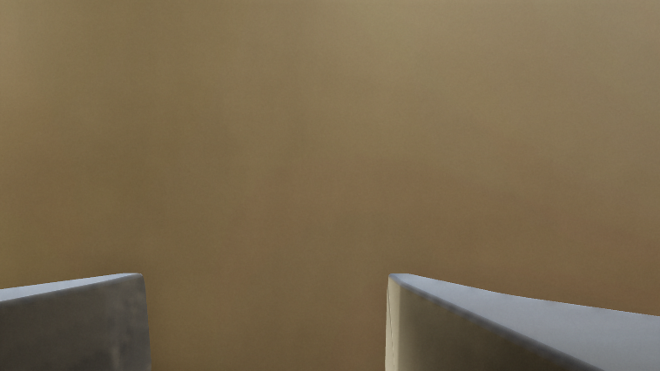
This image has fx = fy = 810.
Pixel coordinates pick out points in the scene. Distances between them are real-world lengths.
measured distance point x=222, y=368 to point x=363, y=328: 1 inch.
depth of point x=648, y=242: 6 inches.
camera-to-point x=235, y=320 distance: 6 inches.
viewer distance to point x=363, y=328: 6 inches.
point x=222, y=368 camera distance: 6 inches.
point x=374, y=228 ↔ point x=252, y=272 distance: 1 inch.
